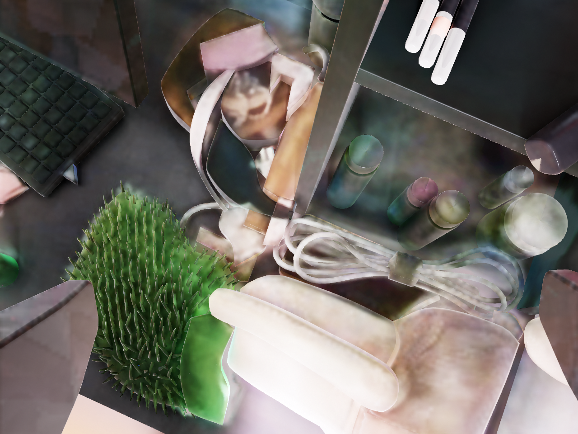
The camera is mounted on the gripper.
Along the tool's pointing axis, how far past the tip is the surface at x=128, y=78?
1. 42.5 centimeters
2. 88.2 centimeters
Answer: 1. 42.5 centimeters
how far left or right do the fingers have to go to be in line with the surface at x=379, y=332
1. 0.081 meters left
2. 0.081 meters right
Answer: 2. 0.081 meters right
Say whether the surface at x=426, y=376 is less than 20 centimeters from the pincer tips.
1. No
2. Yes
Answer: 1. No
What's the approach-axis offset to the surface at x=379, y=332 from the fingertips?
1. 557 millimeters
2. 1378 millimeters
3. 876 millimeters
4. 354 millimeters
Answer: 4. 354 millimeters
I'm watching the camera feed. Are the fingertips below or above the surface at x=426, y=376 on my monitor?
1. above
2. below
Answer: 1. above
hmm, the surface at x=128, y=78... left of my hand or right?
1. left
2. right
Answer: 1. left
